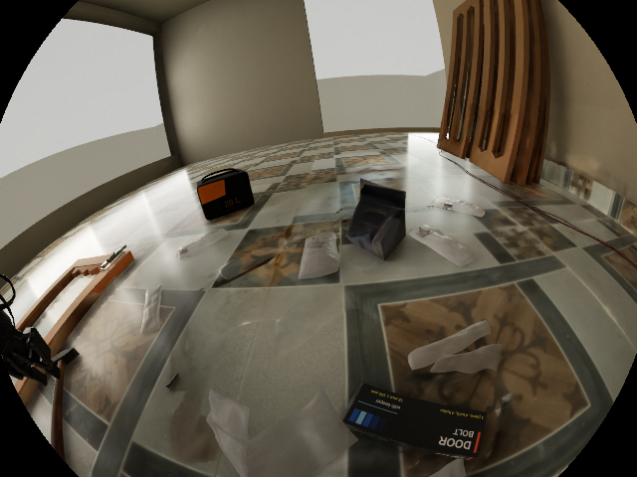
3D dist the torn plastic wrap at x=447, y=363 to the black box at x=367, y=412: 11 cm
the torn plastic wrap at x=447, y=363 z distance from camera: 21 cm
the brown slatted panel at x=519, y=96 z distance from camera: 53 cm
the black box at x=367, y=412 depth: 17 cm
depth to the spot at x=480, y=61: 80 cm
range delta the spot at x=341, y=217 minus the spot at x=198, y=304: 24 cm
